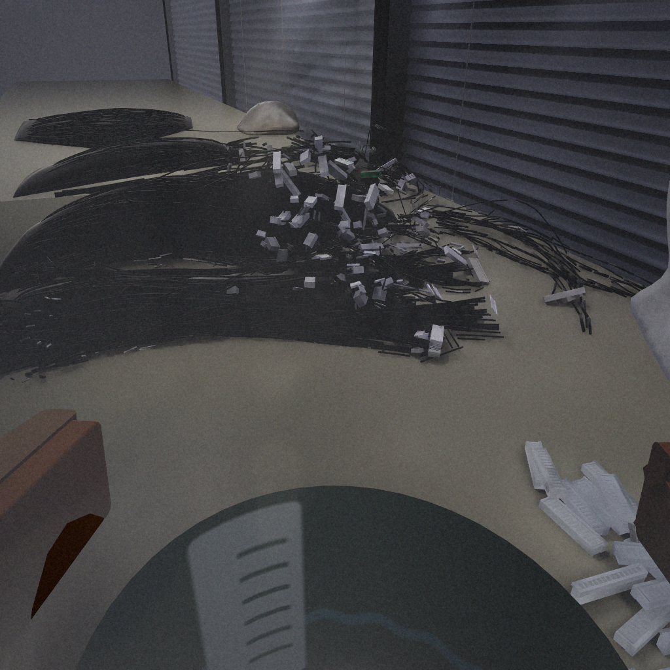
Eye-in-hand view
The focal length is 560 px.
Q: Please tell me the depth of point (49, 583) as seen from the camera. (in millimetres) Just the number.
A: 55
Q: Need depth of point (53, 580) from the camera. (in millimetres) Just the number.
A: 56
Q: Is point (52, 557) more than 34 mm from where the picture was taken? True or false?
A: True
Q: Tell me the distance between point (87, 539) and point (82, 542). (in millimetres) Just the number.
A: 1
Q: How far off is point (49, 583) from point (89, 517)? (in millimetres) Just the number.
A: 9
